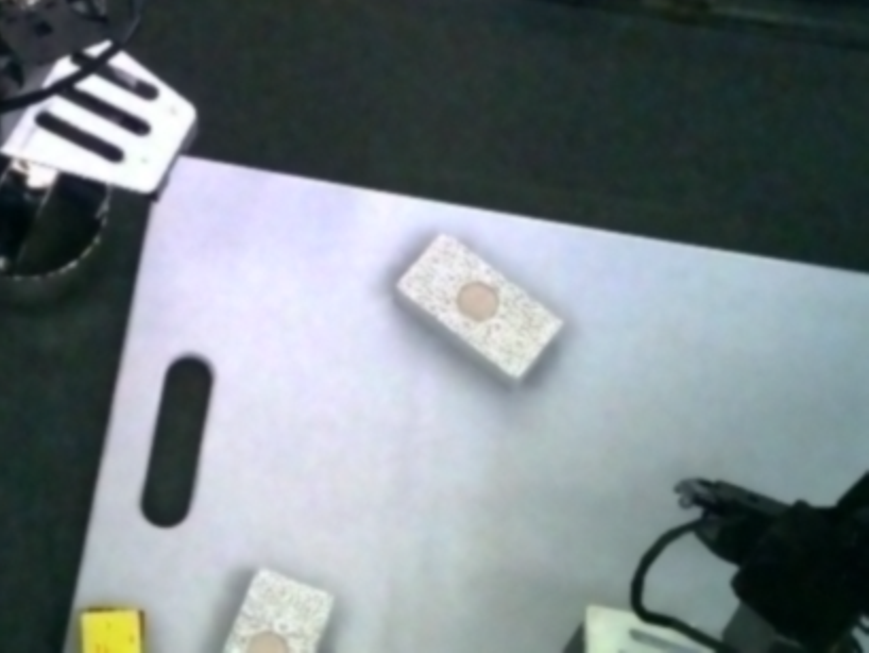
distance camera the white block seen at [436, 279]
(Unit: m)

1.38 m

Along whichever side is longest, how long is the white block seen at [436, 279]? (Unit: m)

0.07 m

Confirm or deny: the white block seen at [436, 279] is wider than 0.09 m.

no

